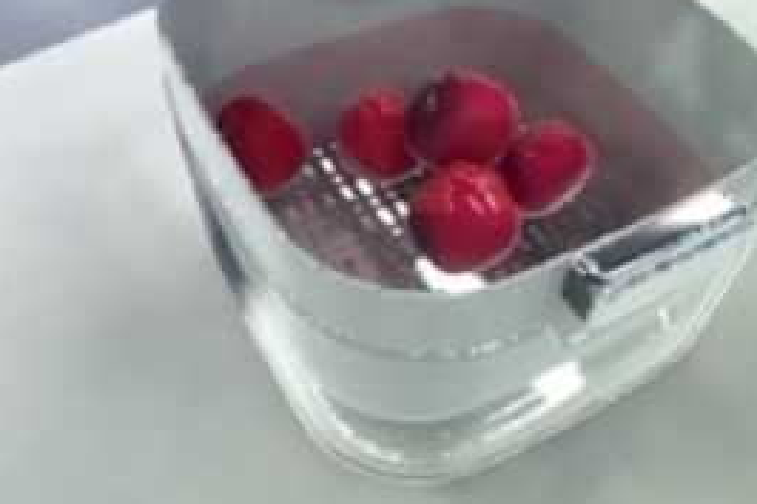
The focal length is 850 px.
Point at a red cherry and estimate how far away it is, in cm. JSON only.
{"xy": [456, 101], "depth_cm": 23.2}
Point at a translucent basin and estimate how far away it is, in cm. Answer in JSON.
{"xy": [488, 417], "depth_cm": 19.2}
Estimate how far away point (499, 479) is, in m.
0.223
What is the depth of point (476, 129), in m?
0.233
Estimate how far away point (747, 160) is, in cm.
21.2
